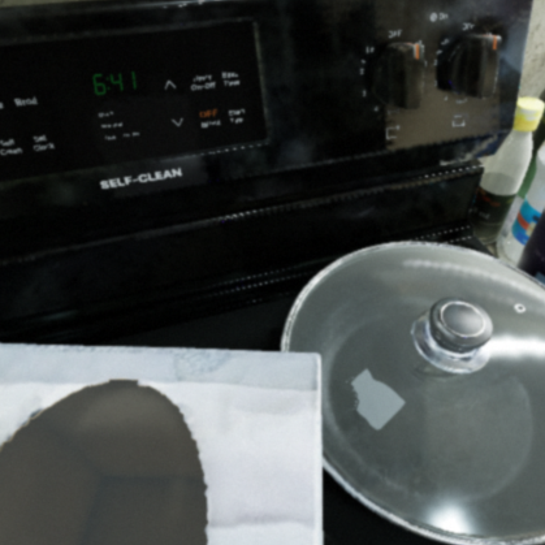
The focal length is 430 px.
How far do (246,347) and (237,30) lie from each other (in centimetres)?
28.9

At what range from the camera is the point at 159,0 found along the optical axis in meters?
0.311

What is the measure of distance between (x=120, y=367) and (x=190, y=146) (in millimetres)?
274

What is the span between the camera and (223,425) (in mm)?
115

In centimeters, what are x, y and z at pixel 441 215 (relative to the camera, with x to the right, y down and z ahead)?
(21.4, -7.2, 51.9)

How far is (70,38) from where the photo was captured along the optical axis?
312 millimetres

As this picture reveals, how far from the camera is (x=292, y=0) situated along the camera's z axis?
1.071 ft

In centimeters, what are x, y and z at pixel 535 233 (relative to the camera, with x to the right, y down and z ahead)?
(29.7, -4.4, 45.7)

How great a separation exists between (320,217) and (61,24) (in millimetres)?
283

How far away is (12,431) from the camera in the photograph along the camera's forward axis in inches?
4.62

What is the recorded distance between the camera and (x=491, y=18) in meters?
0.365

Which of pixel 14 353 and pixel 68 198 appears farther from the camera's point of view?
pixel 68 198

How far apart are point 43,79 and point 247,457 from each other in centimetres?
32.4

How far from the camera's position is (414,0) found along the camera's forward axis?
1.130 feet

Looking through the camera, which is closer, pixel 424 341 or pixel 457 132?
pixel 424 341

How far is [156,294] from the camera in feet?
1.558

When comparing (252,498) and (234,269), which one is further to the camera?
(234,269)

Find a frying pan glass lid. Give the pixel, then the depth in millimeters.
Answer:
(483,390), 292 millimeters
